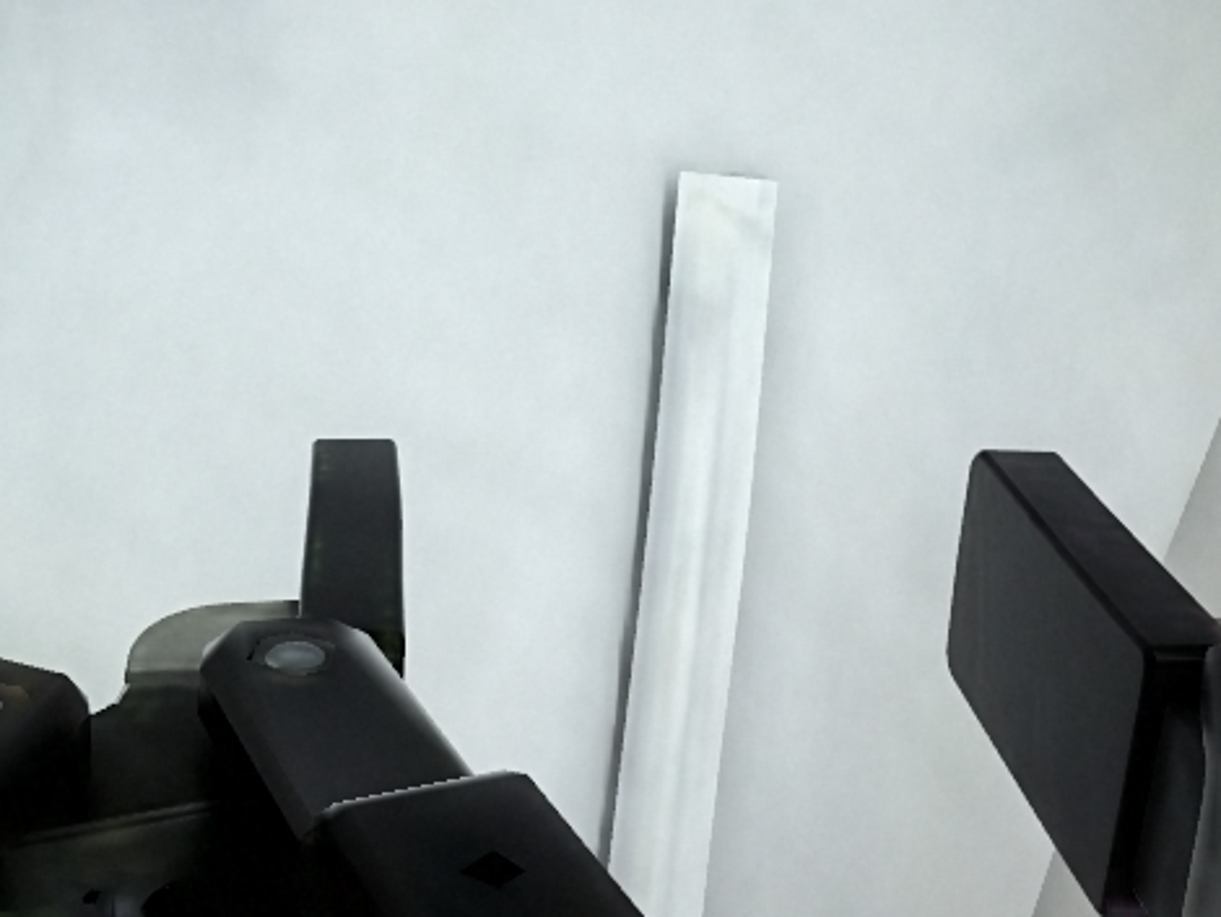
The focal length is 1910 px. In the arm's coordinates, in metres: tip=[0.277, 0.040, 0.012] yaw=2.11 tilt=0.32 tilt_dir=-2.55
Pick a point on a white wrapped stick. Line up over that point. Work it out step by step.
White wrapped stick: pixel (661, 853)
Going straight down, the gripper lands at: (553, 450)
Error right in the picture ≈ 0.016 m
Error up in the picture ≈ -0.055 m
Picture right, in the arm's axes = (cos(yaw), sin(yaw)) = (cos(2.11), sin(2.11)) = (-0.513, 0.858)
Picture up, in the arm's axes = (-sin(yaw), cos(yaw)) = (-0.858, -0.513)
Move = error right * picture right + error up * picture up = 0.016 * (-0.513, 0.858) + (-0.055) * (-0.858, -0.513) = (0.039, 0.042) m
Goal = tip + move = (0.277, 0.040) + (0.039, 0.042) = (0.316, 0.082) m
Length of the move = sqrt(0.039^2 + 0.042^2) = 0.057 m
Lined up before moving (within 0.02 m)? 0.057 >= 0.02, so no
